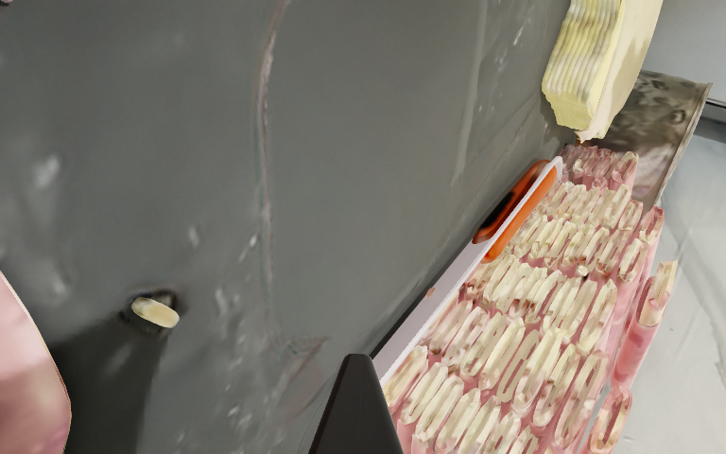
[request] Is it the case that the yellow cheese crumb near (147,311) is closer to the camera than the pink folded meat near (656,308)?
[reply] yes
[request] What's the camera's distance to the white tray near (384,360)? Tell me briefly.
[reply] Looks like 35.5 cm.
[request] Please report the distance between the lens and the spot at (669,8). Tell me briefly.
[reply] Looks like 73.9 cm.
